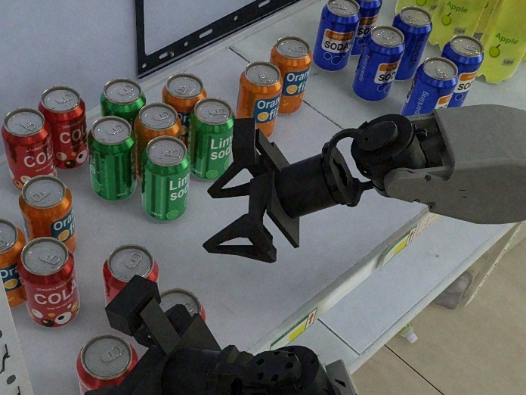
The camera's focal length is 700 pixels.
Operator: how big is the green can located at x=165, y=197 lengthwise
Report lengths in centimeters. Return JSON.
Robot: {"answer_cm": 12.0}
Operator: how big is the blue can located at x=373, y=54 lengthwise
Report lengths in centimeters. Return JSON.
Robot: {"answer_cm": 12.2}
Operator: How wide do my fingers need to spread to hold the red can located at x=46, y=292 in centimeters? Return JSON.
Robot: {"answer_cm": 6.4}
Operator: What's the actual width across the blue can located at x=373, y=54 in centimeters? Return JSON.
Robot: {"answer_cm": 6.5}
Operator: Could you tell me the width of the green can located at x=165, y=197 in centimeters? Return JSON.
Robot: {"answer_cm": 6.6}
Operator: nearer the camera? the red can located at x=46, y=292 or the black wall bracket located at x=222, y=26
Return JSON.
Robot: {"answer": "red can"}
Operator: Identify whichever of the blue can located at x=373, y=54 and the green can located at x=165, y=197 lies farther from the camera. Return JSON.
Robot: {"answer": "blue can"}
